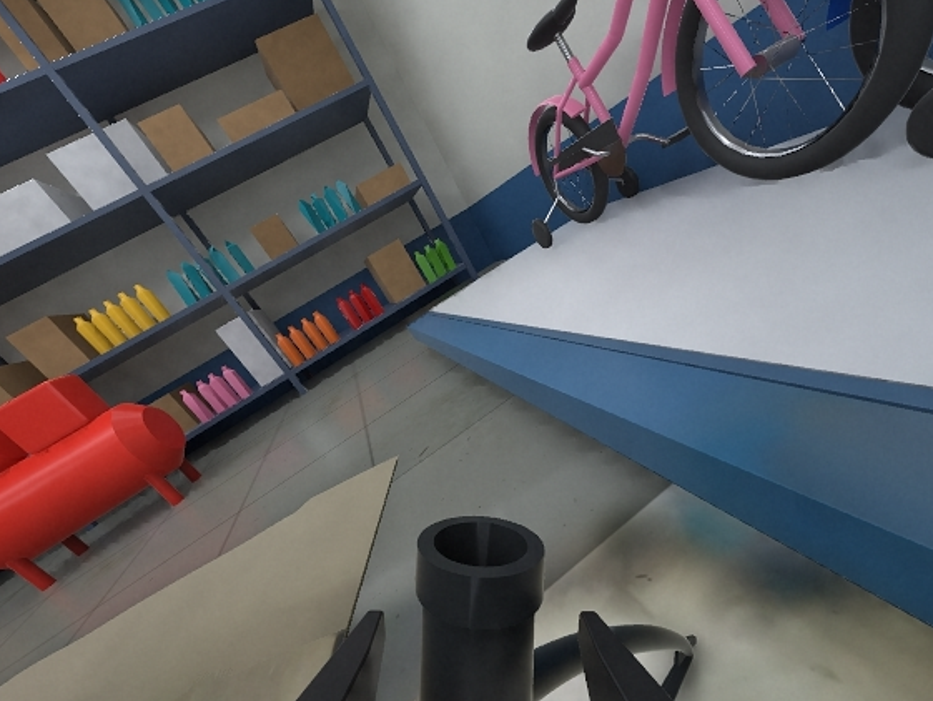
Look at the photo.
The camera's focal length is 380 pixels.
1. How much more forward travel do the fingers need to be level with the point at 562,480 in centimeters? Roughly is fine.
37 cm
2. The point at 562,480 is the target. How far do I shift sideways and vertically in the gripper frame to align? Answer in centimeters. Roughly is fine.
right by 12 cm, then down by 18 cm
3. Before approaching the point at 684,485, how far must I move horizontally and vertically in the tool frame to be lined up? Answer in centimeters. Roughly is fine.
right by 18 cm, then down by 8 cm
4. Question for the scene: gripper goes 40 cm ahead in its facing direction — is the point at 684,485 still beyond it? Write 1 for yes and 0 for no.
0
